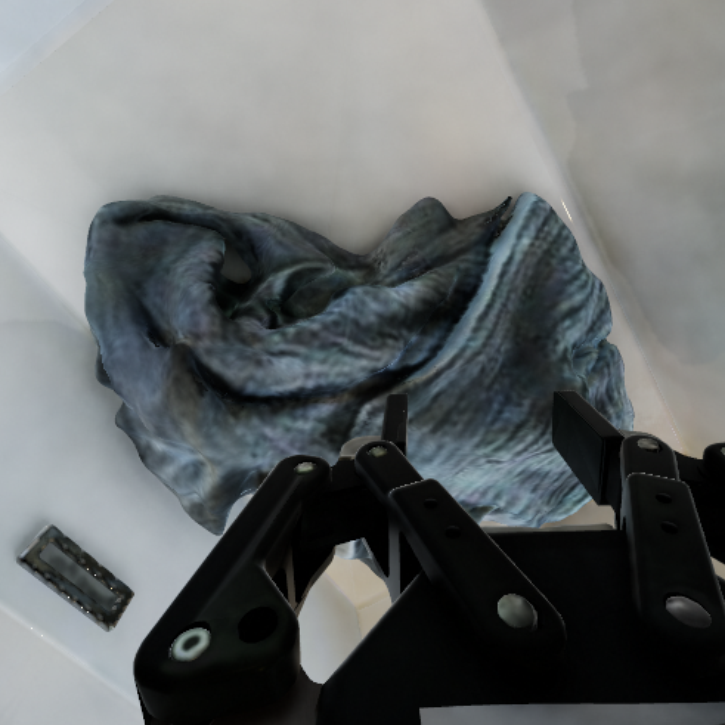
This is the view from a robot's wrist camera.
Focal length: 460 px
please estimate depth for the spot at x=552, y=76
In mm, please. ~184 millimeters
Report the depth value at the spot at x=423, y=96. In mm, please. ~209 millimeters
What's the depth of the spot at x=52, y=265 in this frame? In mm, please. ~256 millimeters
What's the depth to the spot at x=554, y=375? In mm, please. ~193 millimeters
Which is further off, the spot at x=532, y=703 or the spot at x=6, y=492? The spot at x=6, y=492
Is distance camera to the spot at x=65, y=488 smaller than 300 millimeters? Yep
